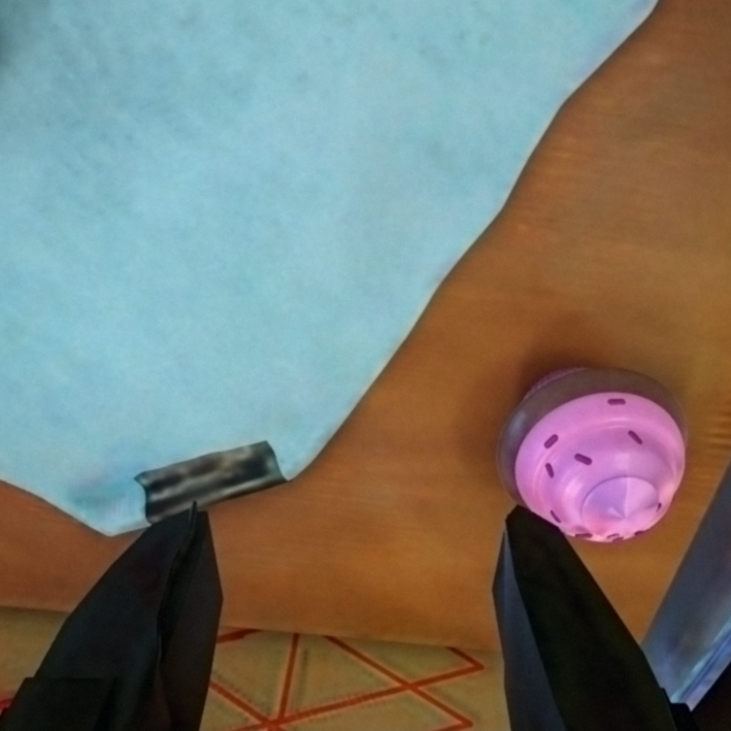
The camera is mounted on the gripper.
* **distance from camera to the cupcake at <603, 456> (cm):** 15.5
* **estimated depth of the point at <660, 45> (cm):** 15.3
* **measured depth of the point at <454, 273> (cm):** 18.0
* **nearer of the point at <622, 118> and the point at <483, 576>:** point at <622, 118>
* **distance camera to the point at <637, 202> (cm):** 17.1
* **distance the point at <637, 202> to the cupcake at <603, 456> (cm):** 7.0
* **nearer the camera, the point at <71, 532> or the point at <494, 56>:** point at <494, 56>
